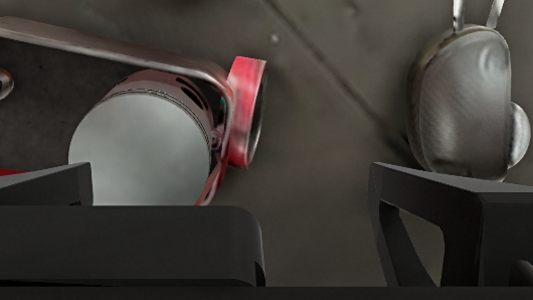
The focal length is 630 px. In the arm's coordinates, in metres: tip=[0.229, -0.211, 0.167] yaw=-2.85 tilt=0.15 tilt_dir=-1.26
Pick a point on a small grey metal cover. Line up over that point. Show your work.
Small grey metal cover: at (441, 75)
Where the gripper would land: (230, 98)
Error right in the image: about 0.113 m
Error up in the image: about 0.010 m
Image right, in the arm's axes = (cos(yaw), sin(yaw)) = (cos(-2.85), sin(-2.85)) = (-0.958, -0.287)
Image up, in the arm's axes = (-sin(yaw), cos(yaw)) = (0.287, -0.958)
Move = error right * image right + error up * image up = 0.113 * (-0.958, -0.287) + 0.010 * (0.287, -0.958) = (-0.105, -0.042) m
New position = tip + move = (0.229, -0.211) + (-0.105, -0.042) = (0.124, -0.253) m
Distance to move = sqrt((-0.105)^2 + (-0.042)^2) = 0.113 m
Lined up before the move (within 0.02 m)? 0.113 >= 0.02, so no
